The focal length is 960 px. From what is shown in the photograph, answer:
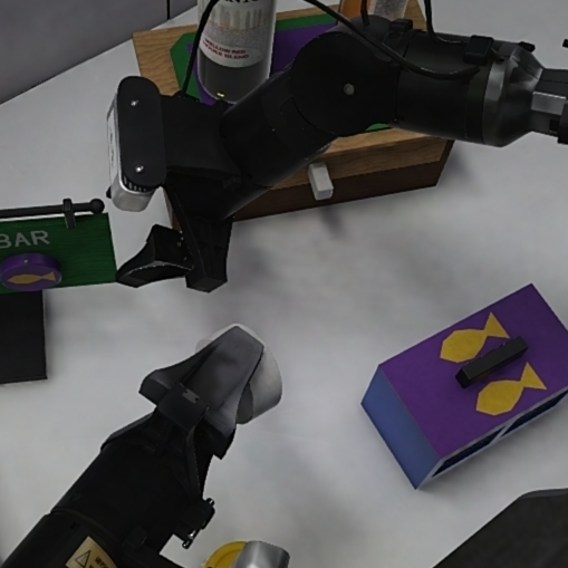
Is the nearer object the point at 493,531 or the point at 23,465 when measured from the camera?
the point at 23,465

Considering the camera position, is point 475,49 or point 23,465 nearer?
point 475,49

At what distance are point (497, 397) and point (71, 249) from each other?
33.4 cm

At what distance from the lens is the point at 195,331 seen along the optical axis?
0.828m

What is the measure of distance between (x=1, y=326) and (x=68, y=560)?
394 mm

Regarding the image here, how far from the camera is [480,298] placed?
0.866 meters

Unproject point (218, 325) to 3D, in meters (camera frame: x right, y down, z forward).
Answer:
(-0.057, 0.036, 0.833)

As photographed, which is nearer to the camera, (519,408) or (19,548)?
(19,548)

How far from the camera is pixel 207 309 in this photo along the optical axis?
839mm

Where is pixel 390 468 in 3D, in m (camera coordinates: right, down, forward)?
(0.087, 0.151, 0.789)

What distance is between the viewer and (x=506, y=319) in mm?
757

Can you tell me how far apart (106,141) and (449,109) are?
470 millimetres

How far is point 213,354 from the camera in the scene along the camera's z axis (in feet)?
1.718

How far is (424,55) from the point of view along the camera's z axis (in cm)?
51.8

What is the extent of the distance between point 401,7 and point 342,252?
22.8 cm

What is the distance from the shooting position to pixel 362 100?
1.743ft

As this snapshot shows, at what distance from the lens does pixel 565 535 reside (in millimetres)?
1534
